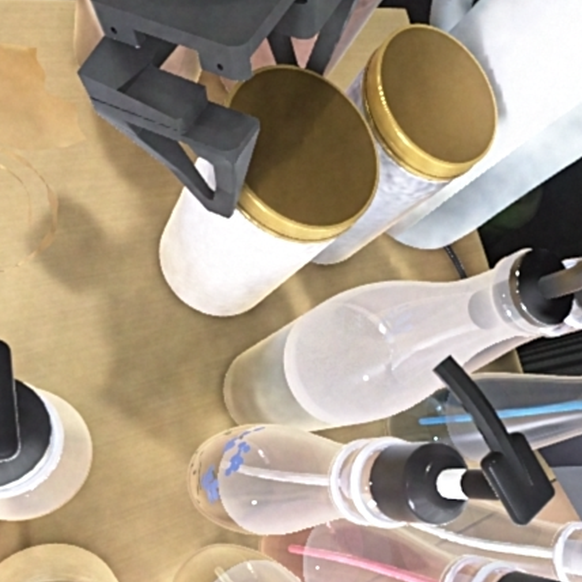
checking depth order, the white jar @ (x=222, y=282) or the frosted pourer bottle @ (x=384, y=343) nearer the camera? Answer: the frosted pourer bottle
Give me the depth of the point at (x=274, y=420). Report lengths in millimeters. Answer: 352 mm
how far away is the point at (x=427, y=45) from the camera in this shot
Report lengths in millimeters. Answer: 356 mm
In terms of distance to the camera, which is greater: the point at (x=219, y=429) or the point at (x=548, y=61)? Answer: the point at (x=219, y=429)
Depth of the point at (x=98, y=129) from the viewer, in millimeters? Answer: 447 mm
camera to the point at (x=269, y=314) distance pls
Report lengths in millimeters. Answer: 454 mm
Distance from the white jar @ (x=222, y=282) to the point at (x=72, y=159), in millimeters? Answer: 154 mm
